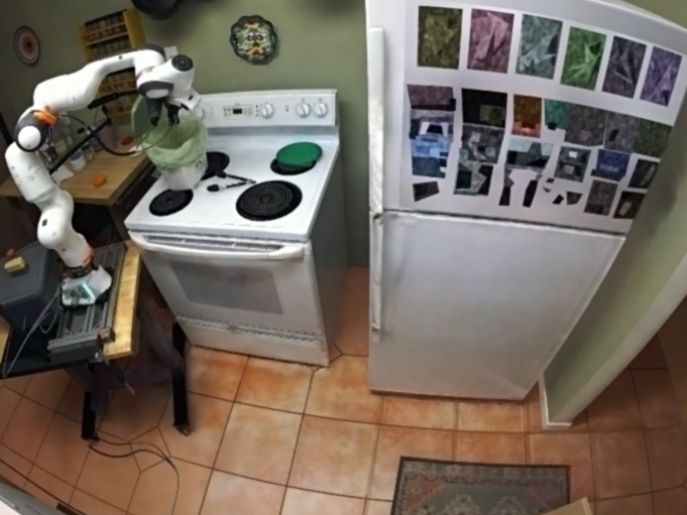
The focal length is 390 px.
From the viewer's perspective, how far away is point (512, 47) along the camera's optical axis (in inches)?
24.97

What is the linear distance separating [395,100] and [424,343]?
89.9 cm

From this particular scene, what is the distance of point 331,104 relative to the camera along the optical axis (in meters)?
1.493

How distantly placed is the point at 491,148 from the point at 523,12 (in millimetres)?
312

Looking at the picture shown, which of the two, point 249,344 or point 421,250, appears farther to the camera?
point 249,344

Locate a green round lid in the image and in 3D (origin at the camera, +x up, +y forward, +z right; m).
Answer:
(306, 156), at (0.413, 1.558, -0.152)

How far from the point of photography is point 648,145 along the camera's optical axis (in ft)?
2.266

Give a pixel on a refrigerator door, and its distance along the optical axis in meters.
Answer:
(439,313), 1.239 meters

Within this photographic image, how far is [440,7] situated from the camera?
0.610 metres

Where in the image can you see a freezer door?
[456, 78]

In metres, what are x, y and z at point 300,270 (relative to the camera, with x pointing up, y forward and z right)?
(-0.046, 1.377, -0.154)

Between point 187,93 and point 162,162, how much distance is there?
0.320 meters

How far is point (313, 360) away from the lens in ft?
6.016

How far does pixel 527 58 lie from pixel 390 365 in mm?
1217

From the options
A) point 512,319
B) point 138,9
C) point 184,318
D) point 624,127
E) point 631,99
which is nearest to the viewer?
point 631,99

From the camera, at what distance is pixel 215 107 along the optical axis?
1572mm

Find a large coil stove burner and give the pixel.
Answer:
(260, 206)

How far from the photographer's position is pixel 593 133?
0.714 metres

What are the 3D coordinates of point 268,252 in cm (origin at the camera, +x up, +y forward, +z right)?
(1.7, 128.7, -24.9)

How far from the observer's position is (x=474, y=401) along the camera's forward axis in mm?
1691

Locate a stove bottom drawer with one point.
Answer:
[202,330]

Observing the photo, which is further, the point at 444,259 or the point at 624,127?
the point at 444,259

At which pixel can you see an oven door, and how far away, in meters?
(214,279), 1.509 meters
